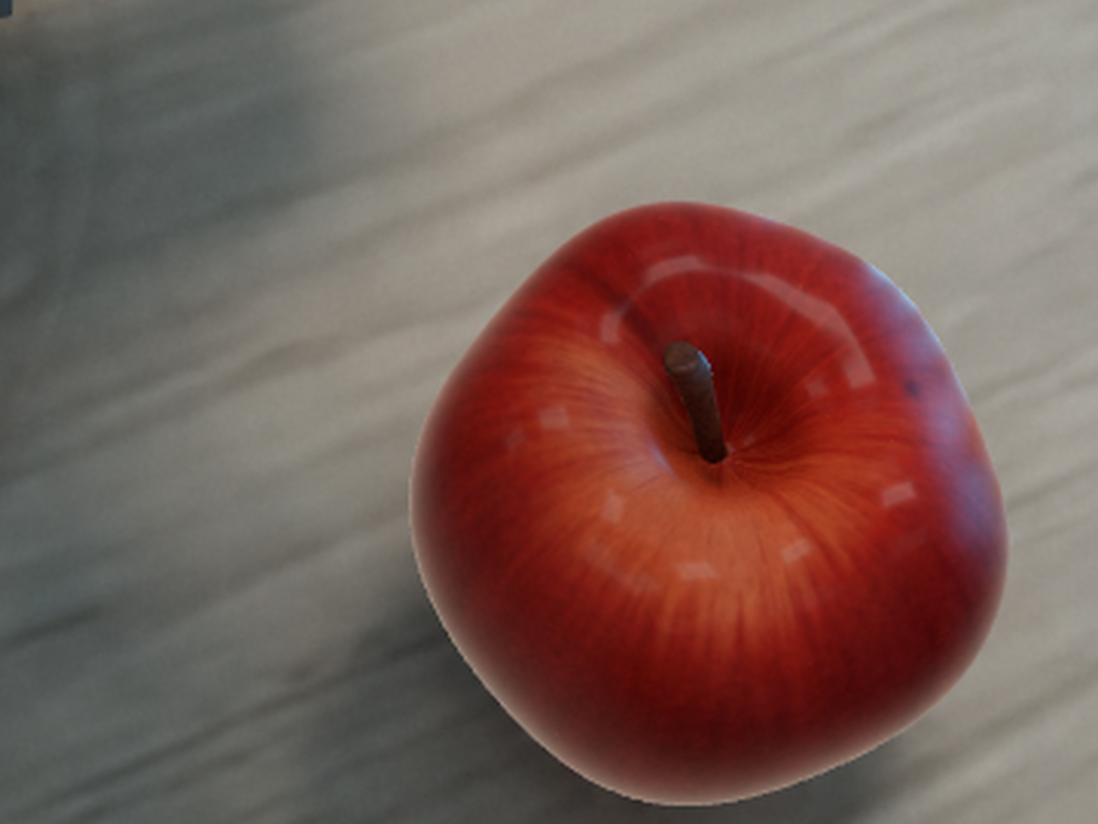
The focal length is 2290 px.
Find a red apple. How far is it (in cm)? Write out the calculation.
Pixel: (684, 535)
Edge pixels: (506, 302), (921, 717)
Size in pixels = √((921 - 506)² + (717 - 302)²) = 587 px
Actual size ≈ 7.0 cm
Distance from the camera = focal length × actual size / size in pixels = 2290 × 7.0 / 587 = 27.3 cm
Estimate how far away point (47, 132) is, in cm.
35.8
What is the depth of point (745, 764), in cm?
27.0
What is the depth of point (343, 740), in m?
0.320
